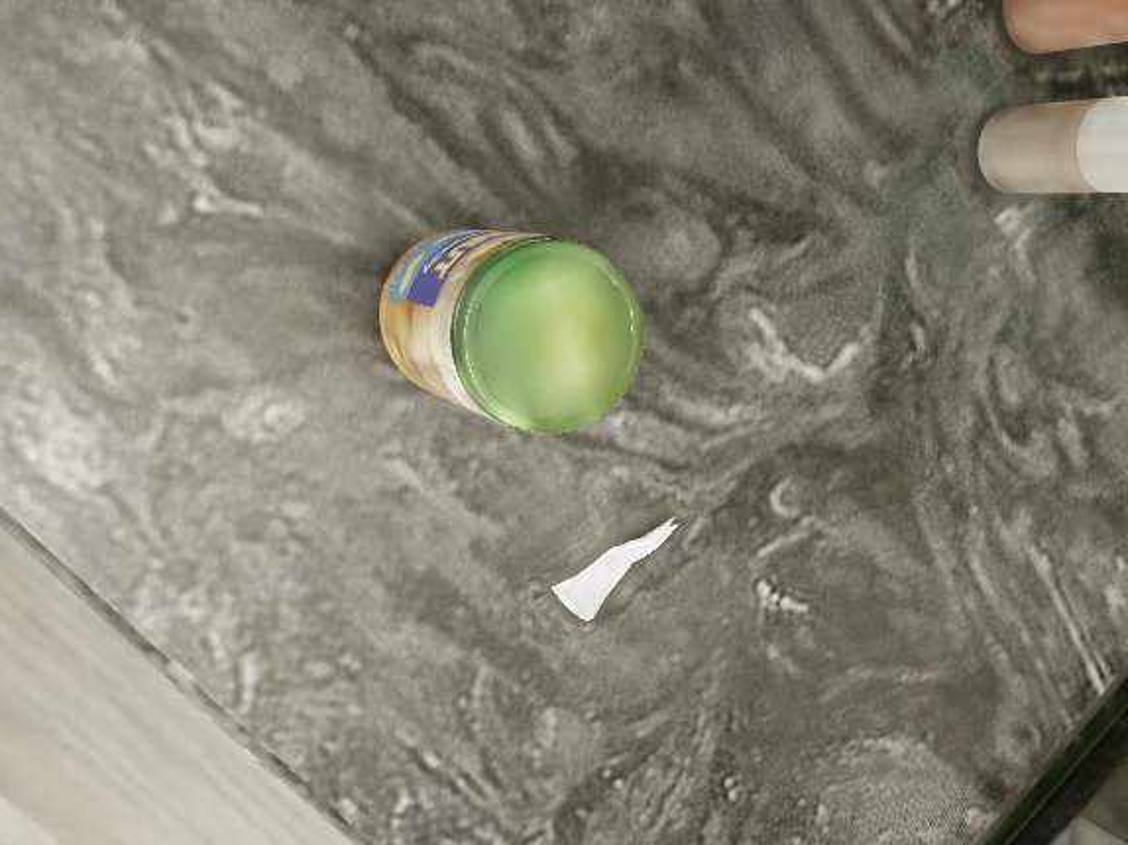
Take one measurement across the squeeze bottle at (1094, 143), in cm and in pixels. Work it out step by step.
Actual size ~ 4.8 cm
Edge pixels: (1094, 98), (1094, 192)
Size in the image = 192 - 98 = 94 px
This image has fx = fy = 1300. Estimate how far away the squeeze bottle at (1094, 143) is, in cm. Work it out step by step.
Depth = focal length * actual size / size in the image = 1300 * 4.8 / 94 = 66.4 cm
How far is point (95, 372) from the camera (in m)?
0.545
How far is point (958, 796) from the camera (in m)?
0.819
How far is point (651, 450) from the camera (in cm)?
67.6
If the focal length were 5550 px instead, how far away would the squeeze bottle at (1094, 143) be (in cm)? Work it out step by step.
Depth = focal length * actual size / size in the image = 5550 * 4.8 / 94 = 283.4 cm
